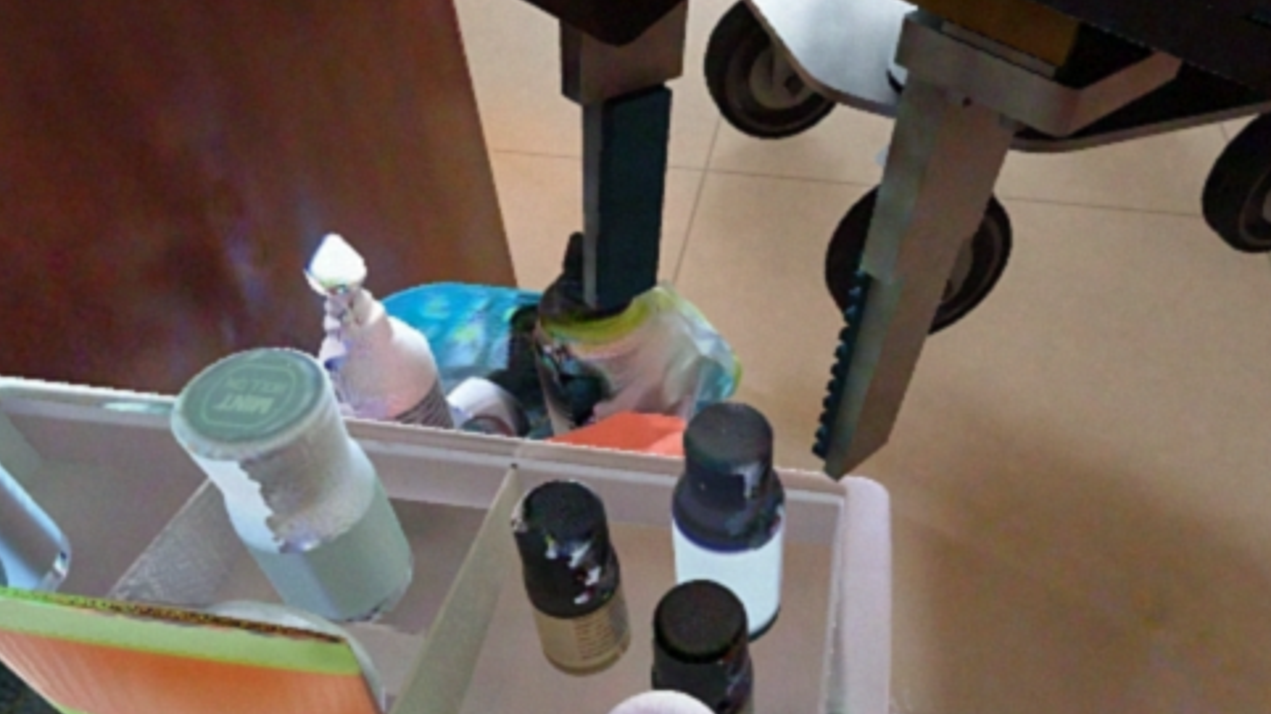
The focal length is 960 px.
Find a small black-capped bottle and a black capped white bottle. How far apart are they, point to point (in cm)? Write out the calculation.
Small black-capped bottle: at (570, 541), depth ≈ 21.0 cm
Black capped white bottle: at (742, 546), depth ≈ 22.1 cm
Gap in the image plane ≈ 3.7 cm
Depth gap = 22.1 − 21.0 = 1.1 cm
Straight-line distance = √(gap in the image plane² + depth gap²) = √(3.7² + 1.1²) = 3.9 cm
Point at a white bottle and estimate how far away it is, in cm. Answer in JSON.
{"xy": [341, 533], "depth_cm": 23.0}
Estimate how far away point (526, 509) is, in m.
0.215
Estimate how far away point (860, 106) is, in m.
0.685
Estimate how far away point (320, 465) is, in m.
0.216
